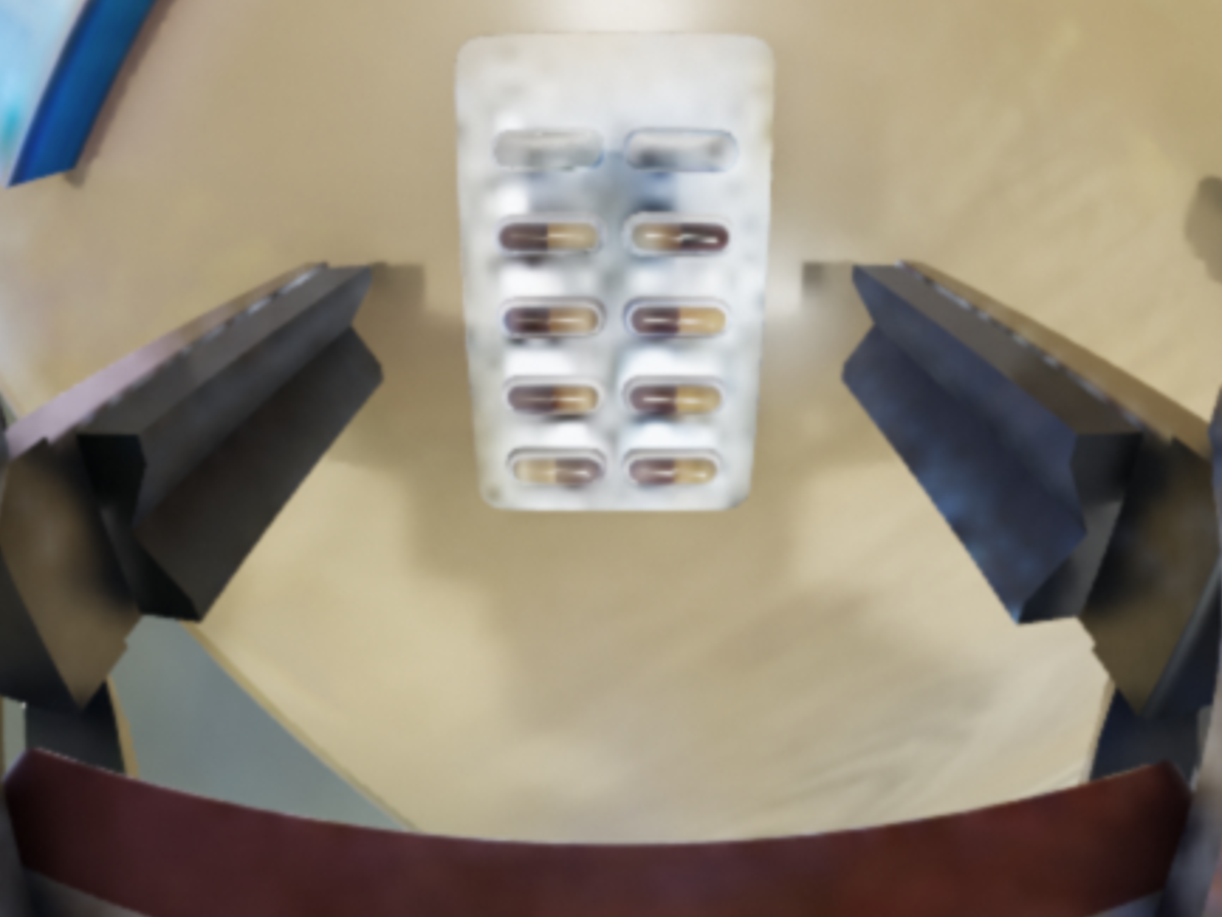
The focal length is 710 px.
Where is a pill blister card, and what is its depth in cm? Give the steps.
Position in the image: (656, 323)
Edge pixels: (463, 270), (767, 270)
Size in the image = 767 - 463 = 304 px
Actual size ≈ 6.0 cm
Distance from the camera = focal length · actual size / size in the image = 710 · 6.0 / 304 = 14.0 cm
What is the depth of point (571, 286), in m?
0.138
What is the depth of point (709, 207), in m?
0.132
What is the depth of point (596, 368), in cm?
14.4
